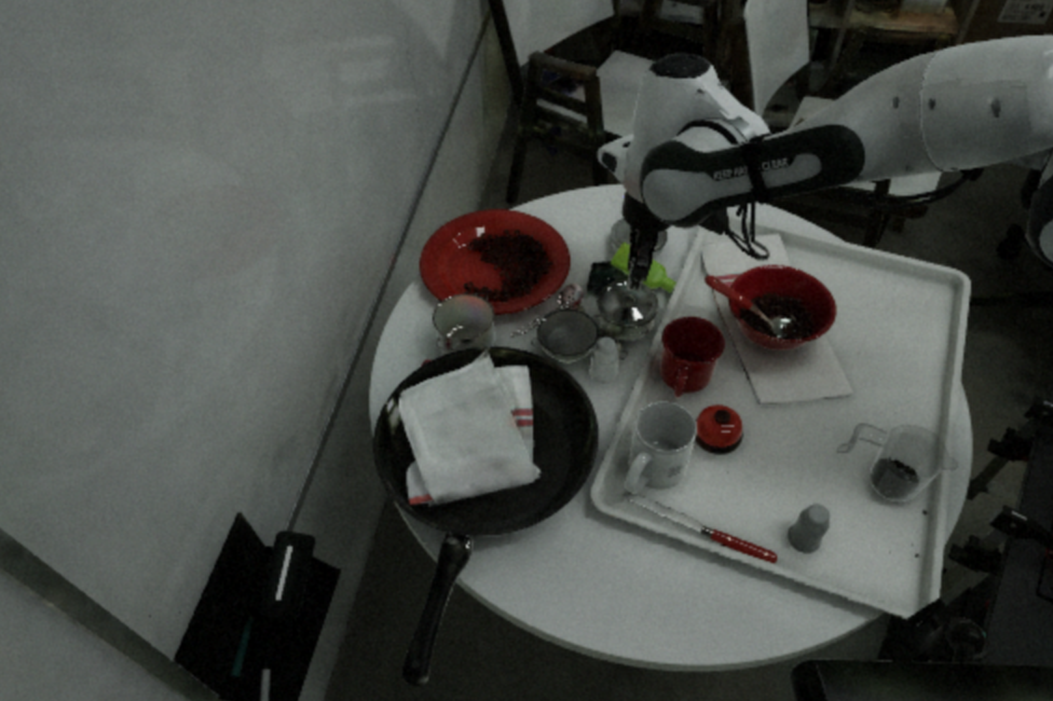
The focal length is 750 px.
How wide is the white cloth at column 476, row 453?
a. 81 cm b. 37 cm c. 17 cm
c
